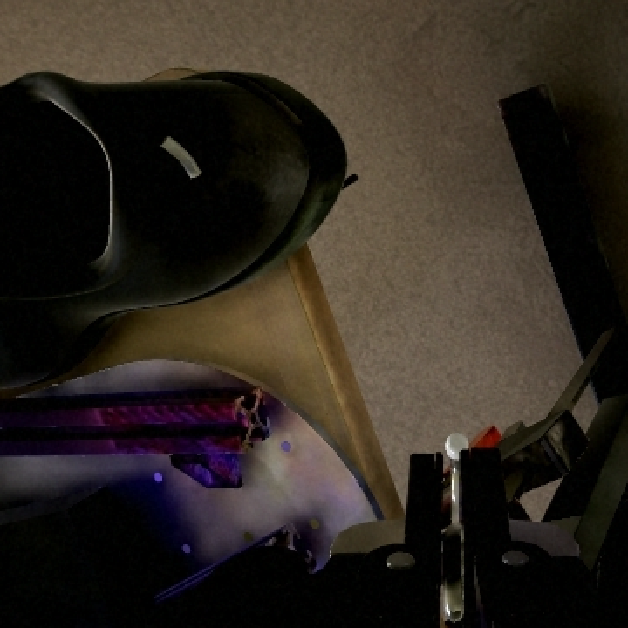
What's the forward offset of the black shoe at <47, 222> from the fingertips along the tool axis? About 22 centimetres along the axis.
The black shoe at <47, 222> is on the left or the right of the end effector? Should be left.
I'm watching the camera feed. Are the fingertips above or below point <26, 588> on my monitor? In the photo, the fingertips are above point <26, 588>.
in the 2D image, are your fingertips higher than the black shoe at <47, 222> No.
